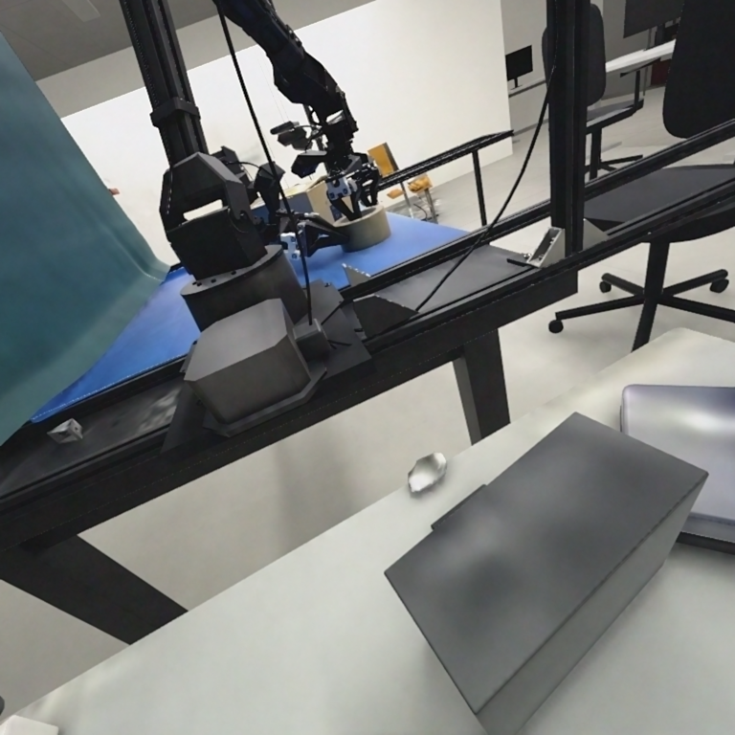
From the camera, how far is the dark box at <501, 599> (inches)? Just the number. -> 4.0
Is the spot at <447, 586> farther from the camera than the corner bracket at <73, 428>, or is it the other way around? -> corner bracket at <73, 428>
Need depth of the spot at <189, 634> from the camera. Answer in inches. Just the number. -> 7.8
what is distance between the dark box at <501, 599> and the spot at <586, 502>
Answer in inches. Just the number. -> 1.7
If I'm looking through this camera, how far away is the spot at <703, 601> (inches)? Just the number. -> 5.6
